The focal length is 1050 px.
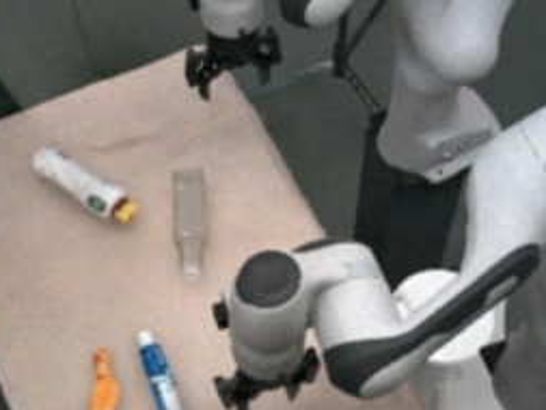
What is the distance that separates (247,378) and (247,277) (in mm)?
203

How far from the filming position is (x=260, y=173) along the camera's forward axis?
193.7cm

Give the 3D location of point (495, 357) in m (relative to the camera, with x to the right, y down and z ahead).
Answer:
(0.356, 0.245, 1.720)

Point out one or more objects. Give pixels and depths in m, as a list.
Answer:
- white bottle [72, 178]: 1.866 m
- orange rubber chicken toy [100, 359]: 1.712 m
- translucent bottle [182, 193]: 1.843 m

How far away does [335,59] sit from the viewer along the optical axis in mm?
2713

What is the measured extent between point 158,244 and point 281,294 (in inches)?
30.63

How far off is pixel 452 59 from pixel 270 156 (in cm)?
47.0

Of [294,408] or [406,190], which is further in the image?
[406,190]

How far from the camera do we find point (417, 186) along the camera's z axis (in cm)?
191.6

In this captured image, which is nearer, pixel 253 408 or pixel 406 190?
pixel 253 408

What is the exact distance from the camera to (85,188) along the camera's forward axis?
1850 millimetres

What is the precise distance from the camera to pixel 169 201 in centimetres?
190.5

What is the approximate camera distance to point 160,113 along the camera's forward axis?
2.02 metres

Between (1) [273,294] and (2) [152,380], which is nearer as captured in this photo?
(1) [273,294]

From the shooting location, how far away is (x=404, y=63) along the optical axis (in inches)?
69.02

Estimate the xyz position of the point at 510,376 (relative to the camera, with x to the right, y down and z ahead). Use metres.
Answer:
(0.362, 0.263, 1.637)

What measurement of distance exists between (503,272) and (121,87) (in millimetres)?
1144

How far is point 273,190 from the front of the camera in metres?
1.92
